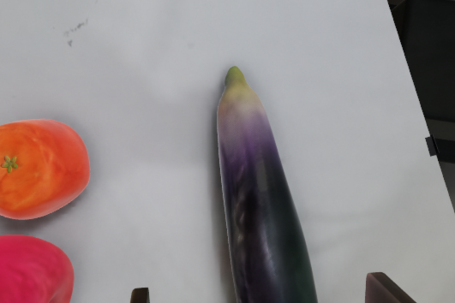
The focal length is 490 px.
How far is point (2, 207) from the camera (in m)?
0.261
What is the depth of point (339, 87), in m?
0.316
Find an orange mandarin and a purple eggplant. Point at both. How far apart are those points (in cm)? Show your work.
Orange mandarin: pixel (44, 170), depth ≈ 25.8 cm
Purple eggplant: pixel (273, 293), depth ≈ 27.5 cm
Offset across the image ≈ 14.1 cm
Depth offset = 27.5 - 25.8 = 1.7 cm
Distance = √(offset across the image² + depth offset²) = √(14.1² + 1.7²) = 14.2 cm
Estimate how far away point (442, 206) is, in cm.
32.1
